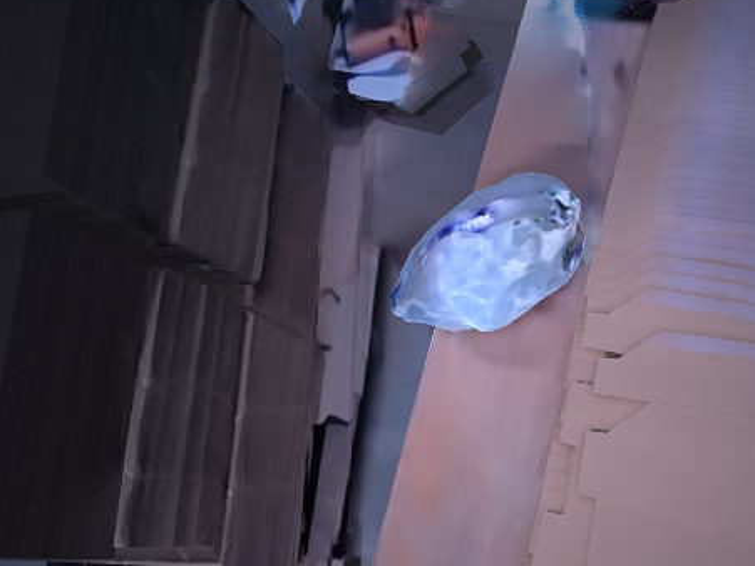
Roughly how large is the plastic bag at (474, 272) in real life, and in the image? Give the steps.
Physical size: about 29.9 cm
Opposite edges: (414, 321), (573, 194)
Size in the image = sqrt((573 - 414)^2 + (321 - 194)^2) = 203 px
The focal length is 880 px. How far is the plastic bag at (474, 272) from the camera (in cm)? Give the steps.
Depth = focal length * physical size / size in the image = 880 * 29.9 / 203 = 129.6 cm
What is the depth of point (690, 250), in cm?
118.6
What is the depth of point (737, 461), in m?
1.08
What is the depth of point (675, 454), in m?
1.10
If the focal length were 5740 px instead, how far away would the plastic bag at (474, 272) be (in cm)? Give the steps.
Depth = focal length * physical size / size in the image = 5740 * 29.9 / 203 = 845.4 cm
